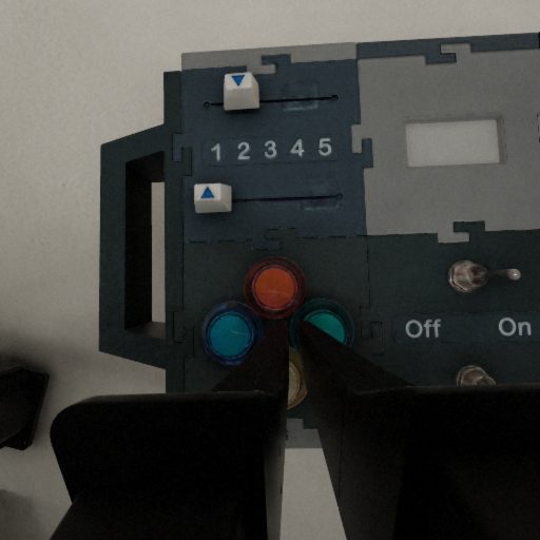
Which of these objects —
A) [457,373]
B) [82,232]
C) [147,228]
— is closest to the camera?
[457,373]

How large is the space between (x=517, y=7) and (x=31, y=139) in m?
0.467

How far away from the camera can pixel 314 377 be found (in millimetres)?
78

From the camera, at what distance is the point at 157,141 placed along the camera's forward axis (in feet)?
0.467

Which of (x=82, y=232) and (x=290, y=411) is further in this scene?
(x=82, y=232)

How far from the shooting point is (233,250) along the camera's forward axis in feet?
0.451

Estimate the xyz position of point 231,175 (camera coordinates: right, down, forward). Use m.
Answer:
(-0.021, -0.052, 0.140)

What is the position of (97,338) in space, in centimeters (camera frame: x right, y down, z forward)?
(-15.4, 6.1, 22.4)

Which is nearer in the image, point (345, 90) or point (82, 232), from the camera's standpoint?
point (345, 90)

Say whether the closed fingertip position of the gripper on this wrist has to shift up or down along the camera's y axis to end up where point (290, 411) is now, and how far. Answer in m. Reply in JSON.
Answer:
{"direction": "down", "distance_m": 0.047}

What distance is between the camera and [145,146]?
0.142m

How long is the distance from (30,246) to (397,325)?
0.308m

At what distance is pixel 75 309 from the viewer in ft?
0.743

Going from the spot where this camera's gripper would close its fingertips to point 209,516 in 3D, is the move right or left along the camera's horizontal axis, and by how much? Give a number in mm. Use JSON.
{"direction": "left", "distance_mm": 17}

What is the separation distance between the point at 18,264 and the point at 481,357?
358 mm

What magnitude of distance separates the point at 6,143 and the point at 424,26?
40.5 cm

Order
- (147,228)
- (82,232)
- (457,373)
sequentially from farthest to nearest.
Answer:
(82,232)
(147,228)
(457,373)

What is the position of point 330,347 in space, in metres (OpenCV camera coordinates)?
(0.018, 0.023, 0.076)

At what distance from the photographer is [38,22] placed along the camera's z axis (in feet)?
0.802

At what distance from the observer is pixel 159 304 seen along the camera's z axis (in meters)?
0.224

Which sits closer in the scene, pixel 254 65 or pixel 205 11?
pixel 254 65

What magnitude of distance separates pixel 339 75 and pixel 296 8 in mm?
168

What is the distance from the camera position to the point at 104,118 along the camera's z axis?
0.776 ft

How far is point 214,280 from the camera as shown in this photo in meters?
0.137

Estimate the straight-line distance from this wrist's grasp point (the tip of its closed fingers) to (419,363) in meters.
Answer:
0.075

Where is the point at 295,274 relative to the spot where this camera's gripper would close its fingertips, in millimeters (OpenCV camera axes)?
(4, -24, 24)

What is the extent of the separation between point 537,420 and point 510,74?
0.626 ft
